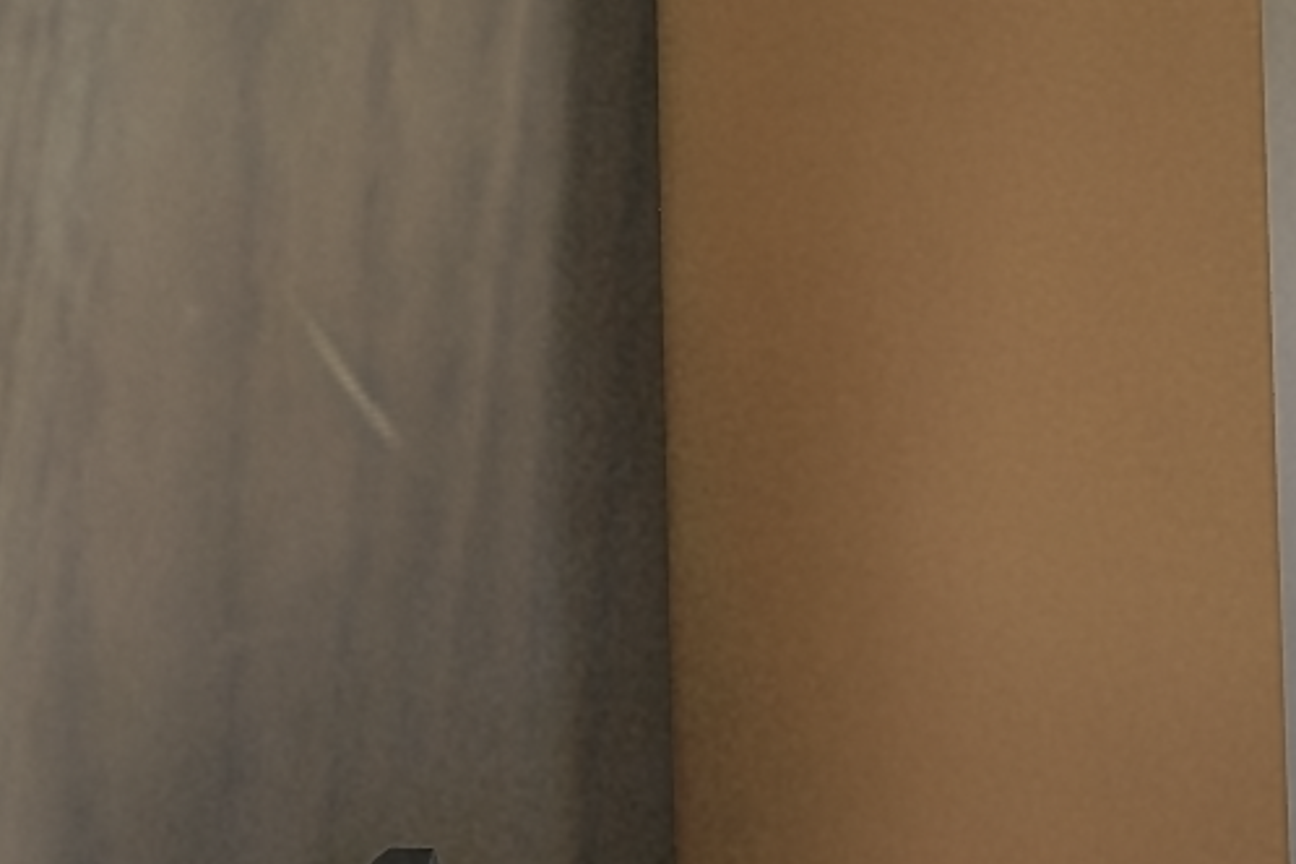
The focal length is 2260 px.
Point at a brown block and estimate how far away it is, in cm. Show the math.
Pixel: (1065, 24)
Opposite edges: (664, 341), (1272, 325)
Apparent span = √((1272 − 664)² + (341 − 325)²) = 608 px
Actual span ≈ 3.8 cm
Depth = focal length × actual span / apparent span = 2260 × 3.8 / 608 = 14.1 cm
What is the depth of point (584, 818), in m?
0.19
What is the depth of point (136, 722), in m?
0.19
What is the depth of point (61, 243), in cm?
19.6
